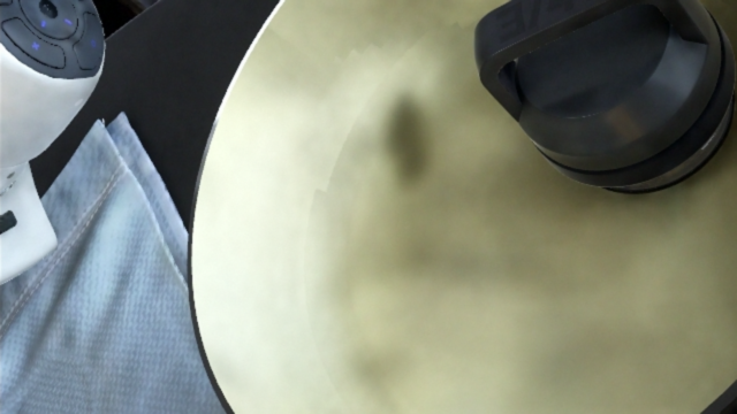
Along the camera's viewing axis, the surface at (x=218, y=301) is 36.5 cm out.
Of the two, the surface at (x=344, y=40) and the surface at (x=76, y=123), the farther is the surface at (x=76, y=123).
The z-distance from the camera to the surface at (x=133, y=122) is 58.2 cm.
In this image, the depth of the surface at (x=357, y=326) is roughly 38.5 cm.
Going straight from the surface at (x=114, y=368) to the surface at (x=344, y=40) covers 22.9 cm.
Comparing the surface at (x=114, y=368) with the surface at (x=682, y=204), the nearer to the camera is the surface at (x=682, y=204).
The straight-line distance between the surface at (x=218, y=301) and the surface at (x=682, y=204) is 19.4 cm.
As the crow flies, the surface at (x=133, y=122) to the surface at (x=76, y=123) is 7.5 cm.
